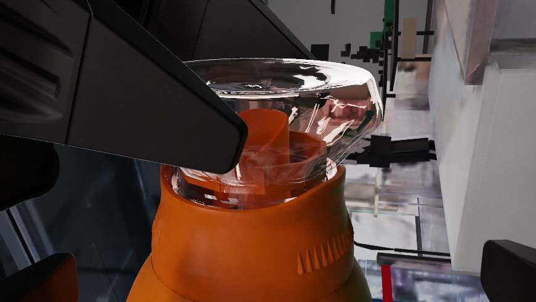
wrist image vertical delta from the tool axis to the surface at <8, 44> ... 5 cm up
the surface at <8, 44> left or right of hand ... left
